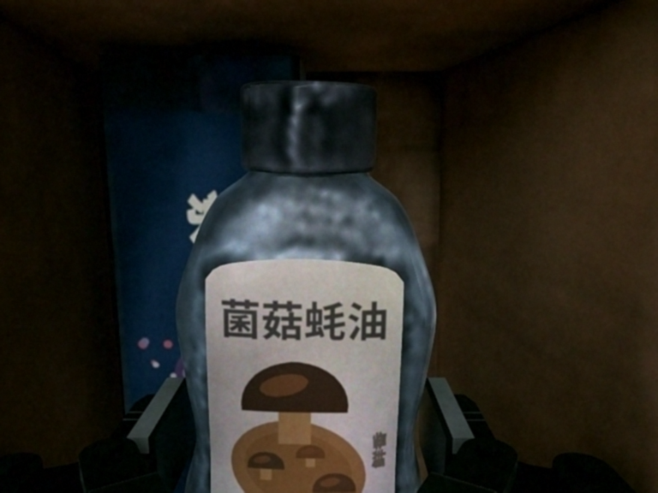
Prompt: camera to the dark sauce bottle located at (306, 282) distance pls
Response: 130 mm

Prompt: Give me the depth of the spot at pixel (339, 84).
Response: 127 mm

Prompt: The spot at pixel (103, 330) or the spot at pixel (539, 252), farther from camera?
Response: The spot at pixel (103, 330)

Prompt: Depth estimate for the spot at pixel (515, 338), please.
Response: 163 mm

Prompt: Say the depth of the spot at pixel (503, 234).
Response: 167 mm

